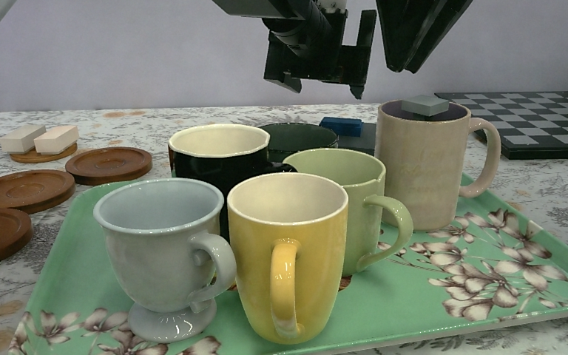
the pale pink block @ [56, 140] distance to camera (cm) = 67.7
the yellow cup @ [272, 282] to the blue toy brick @ [343, 124] dist (cm) = 49.3
depth to the blue toy brick @ [343, 124] (cm) = 73.2
farther one between the point at [435, 33] and the yellow cup @ [272, 282] = point at [435, 33]
the point at [319, 24] camera distance (cm) = 56.5
